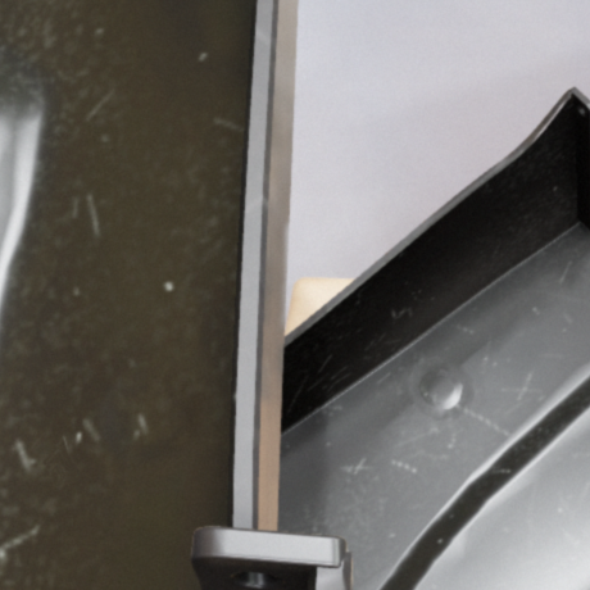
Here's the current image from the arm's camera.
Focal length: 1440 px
closest between the spot at (380, 18) and the spot at (350, 502): the spot at (350, 502)
foreground pick, the spot at (62, 180) vs the spot at (370, 429): the spot at (62, 180)
camera-to-spot at (101, 562) distance: 5 inches
the spot at (41, 332) z distance from camera: 5 inches
straight-line distance the spot at (101, 562) to the spot at (350, 502): 8 inches
the spot at (525, 368) depth: 13 inches
